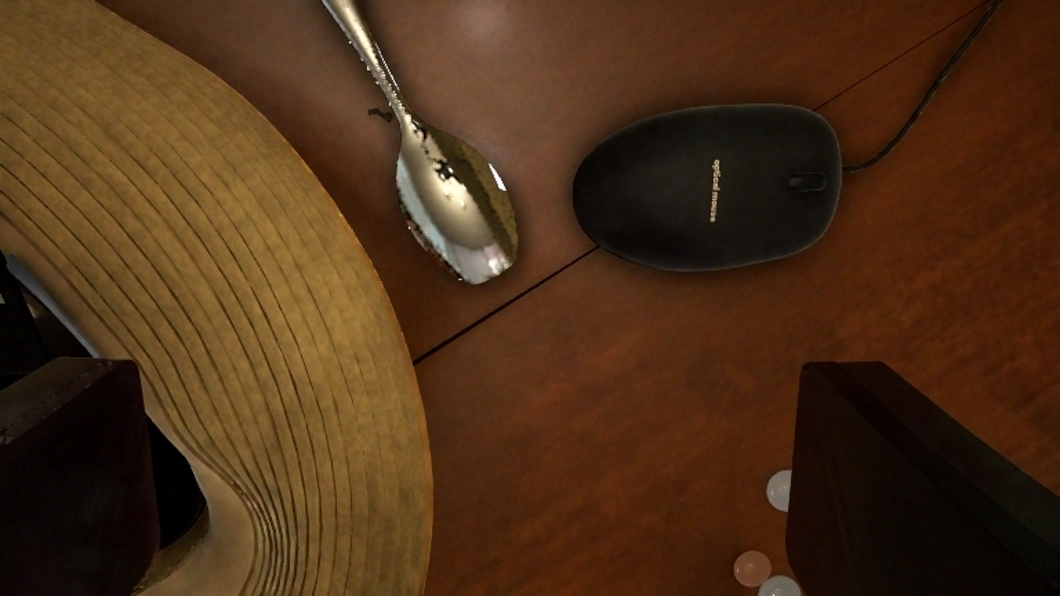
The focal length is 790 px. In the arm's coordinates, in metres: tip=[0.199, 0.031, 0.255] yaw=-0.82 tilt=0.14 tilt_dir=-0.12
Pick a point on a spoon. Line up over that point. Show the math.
Spoon: pixel (458, 204)
Spot straight below the gripper: (455, 229)
Error right in the picture ≈ 0.002 m
Error up in the picture ≈ 0.009 m
Picture right, in the arm's axes = (cos(yaw), sin(yaw)) = (cos(-0.82), sin(-0.82)) = (0.682, -0.731)
Picture up, in the arm's axes = (-sin(yaw), cos(yaw)) = (0.731, 0.682)
Move = error right × picture right + error up × picture up = 0.002 × (0.682, -0.731) + 0.009 × (0.731, 0.682) = (0.008, 0.005) m
Goal = tip + move = (0.199, 0.031) + (0.008, 0.005) = (0.207, 0.036) m
Distance to move = √(0.008² + 0.005²) = 0.009 m
Lined up before the move (within 0.02 m)? 0.009 < 0.02, so yes
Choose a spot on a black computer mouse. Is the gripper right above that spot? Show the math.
Black computer mouse: pixel (712, 197)
Spot straight below the gripper: (455, 229)
Error right in the picture ≈ 0.096 m
Error up in the picture ≈ 0.013 m
Picture right, in the arm's axes = (cos(yaw), sin(yaw)) = (cos(-0.82), sin(-0.82)) = (0.682, -0.731)
Picture up, in the arm's axes = (-sin(yaw), cos(yaw)) = (0.731, 0.682)
Move = error right × picture right + error up × picture up = 0.096 × (0.682, -0.731) + 0.013 × (0.731, 0.682) = (0.075, -0.061) m
Goal = tip + move = (0.199, 0.031) + (0.075, -0.061) = (0.274, -0.030) m
Distance to move = √(0.075² + (-0.061)²) = 0.097 m
Lined up (within 0.02 m)? 0.097 ≥ 0.02, so no
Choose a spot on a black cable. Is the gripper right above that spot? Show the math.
Black cable: pixel (976, 31)
Spot straight below the gripper: (455, 229)
Error right in the picture ≈ 0.210 m
Error up in the picture ≈ 0.077 m
Picture right, in the arm's axes = (cos(yaw), sin(yaw)) = (cos(-0.82), sin(-0.82)) = (0.682, -0.731)
Picture up, in the arm's axes = (-sin(yaw), cos(yaw)) = (0.731, 0.682)
Move = error right × picture right + error up × picture up = 0.210 × (0.682, -0.731) + 0.077 × (0.731, 0.682) = (0.200, -0.101) m
Goal = tip + move = (0.199, 0.031) + (0.200, -0.101) = (0.399, -0.070) m
Distance to move = √(0.200² + (-0.101)²) = 0.224 m
Lined up (within 0.02 m)? 0.224 ≥ 0.02, so no
